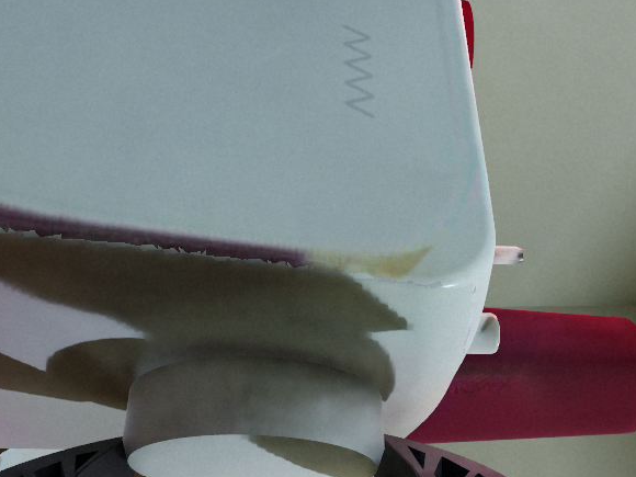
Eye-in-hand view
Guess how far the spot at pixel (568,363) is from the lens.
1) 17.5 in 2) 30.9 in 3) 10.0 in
3
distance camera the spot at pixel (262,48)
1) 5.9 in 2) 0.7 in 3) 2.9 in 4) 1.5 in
1
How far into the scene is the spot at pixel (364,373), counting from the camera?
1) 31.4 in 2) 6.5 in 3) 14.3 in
2
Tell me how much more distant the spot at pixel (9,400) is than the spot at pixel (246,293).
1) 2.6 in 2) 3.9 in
1
